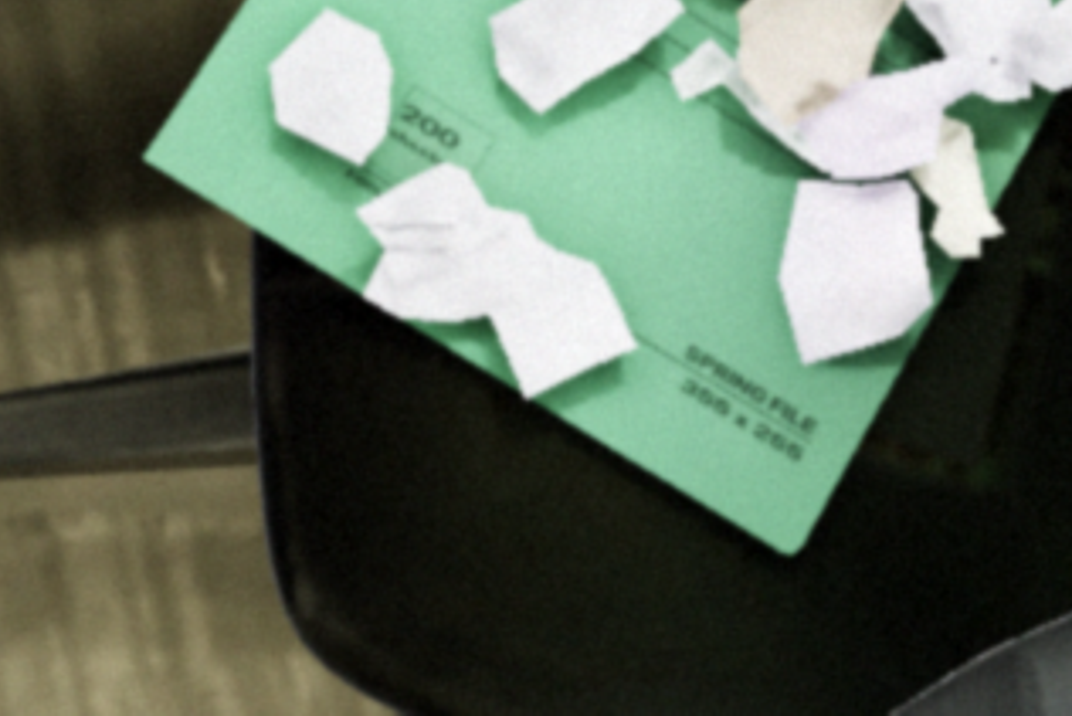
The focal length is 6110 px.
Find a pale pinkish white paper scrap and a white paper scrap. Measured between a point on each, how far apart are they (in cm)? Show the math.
Pale pinkish white paper scrap: at (826, 269), depth ≈ 208.9 cm
White paper scrap: at (317, 100), depth ≈ 206.2 cm
Difference in the image plane ≈ 18.2 cm
Depth difference = 208.9 - 206.2 = 2.7 cm
Straight-line distance = √(difference in the image plane² + depth difference²) = √(18.2² + 2.7²) = 18.4 cm
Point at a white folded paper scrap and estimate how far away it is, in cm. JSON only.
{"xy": [591, 313], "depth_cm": 205.9}
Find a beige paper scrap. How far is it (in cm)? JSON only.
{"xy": [792, 66], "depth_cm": 209.6}
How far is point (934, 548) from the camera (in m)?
2.080
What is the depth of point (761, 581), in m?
2.061
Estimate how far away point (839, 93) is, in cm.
210.3
